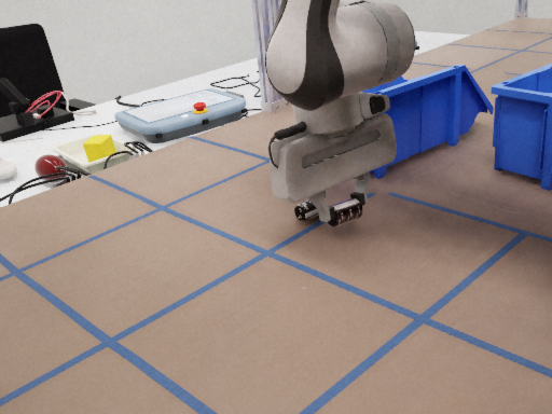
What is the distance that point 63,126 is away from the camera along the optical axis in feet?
5.573

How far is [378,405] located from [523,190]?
503 millimetres

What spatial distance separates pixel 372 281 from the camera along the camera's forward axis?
740 mm

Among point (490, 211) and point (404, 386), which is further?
point (490, 211)

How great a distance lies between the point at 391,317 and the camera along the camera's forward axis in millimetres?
673

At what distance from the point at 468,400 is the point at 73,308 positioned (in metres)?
0.459

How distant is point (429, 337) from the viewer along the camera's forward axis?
0.636 meters

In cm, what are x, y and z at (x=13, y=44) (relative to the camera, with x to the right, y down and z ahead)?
(-89.8, -55.5, 212.5)

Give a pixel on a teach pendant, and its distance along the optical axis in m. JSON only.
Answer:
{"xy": [165, 126], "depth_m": 1.464}

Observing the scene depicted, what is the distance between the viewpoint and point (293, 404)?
56.8cm

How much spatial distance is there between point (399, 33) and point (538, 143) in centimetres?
35.4

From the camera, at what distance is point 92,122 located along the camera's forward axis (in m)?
1.711

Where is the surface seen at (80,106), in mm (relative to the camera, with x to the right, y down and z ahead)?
(-667, -343, 2118)

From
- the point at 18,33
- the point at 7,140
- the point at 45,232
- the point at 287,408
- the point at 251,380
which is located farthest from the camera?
the point at 18,33

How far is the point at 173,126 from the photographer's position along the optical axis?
147.3 centimetres

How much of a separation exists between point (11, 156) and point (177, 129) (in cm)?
41.0

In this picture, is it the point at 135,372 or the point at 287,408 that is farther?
the point at 135,372

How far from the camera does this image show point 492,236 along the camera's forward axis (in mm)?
810

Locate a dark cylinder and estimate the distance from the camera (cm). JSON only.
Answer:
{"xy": [345, 207], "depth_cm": 84.0}
